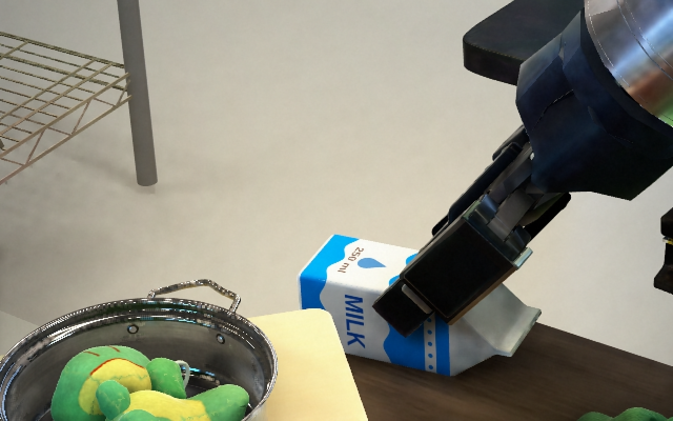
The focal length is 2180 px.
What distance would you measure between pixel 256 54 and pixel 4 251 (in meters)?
0.573

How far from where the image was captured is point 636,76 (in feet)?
2.790

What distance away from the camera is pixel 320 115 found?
279.2 centimetres

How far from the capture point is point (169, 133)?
2769 mm

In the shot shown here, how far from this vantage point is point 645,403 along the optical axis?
0.963 metres

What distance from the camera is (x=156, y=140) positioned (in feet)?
9.032

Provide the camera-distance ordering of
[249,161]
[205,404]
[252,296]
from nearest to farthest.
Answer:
[205,404] → [252,296] → [249,161]

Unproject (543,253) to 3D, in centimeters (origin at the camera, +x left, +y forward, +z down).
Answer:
(-23.4, 246.6, 4.8)

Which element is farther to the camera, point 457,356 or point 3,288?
point 3,288

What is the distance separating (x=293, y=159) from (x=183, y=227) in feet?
0.665

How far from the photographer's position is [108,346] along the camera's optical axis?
2.511 feet

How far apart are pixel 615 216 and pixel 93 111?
721mm

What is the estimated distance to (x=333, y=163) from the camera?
105.36 inches

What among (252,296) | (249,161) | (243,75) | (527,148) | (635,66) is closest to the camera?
(635,66)

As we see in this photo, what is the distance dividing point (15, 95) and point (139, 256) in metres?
0.477

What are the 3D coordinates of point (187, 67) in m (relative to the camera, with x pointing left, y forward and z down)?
(0.200, 2.933, -0.192)

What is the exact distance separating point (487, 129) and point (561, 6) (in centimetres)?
153.0

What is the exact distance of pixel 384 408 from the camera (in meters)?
0.971

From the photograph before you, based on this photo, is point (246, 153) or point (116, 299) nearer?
point (116, 299)

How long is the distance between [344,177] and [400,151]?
93mm

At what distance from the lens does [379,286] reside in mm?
985

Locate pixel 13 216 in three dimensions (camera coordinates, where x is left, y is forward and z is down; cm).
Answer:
(38.5, 260.0, 0.7)

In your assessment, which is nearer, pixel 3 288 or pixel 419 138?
pixel 3 288
